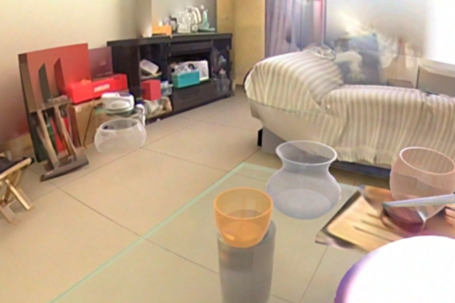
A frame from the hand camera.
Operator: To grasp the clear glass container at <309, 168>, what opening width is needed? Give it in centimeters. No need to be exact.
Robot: roughly 9cm
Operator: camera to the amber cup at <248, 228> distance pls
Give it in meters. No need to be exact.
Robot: roughly 0.32m
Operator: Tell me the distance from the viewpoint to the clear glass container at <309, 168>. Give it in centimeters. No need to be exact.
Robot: roughly 36cm
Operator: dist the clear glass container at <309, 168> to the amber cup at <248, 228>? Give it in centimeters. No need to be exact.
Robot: roughly 11cm
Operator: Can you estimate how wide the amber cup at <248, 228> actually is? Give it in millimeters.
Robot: roughly 64mm
